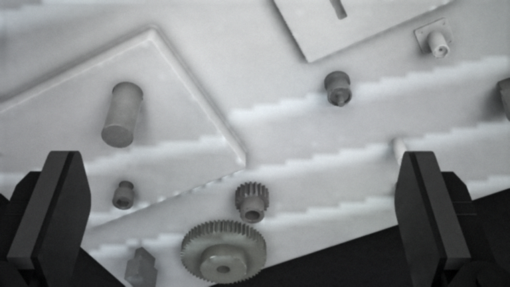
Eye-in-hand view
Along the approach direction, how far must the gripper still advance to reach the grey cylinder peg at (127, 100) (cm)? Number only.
12.8
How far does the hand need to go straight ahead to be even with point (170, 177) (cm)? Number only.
14.5
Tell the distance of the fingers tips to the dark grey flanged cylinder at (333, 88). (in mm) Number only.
169
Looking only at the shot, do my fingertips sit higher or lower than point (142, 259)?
Higher.
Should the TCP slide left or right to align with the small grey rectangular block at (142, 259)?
left
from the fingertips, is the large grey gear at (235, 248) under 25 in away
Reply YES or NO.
YES.
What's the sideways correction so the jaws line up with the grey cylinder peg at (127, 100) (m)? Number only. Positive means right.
-0.064
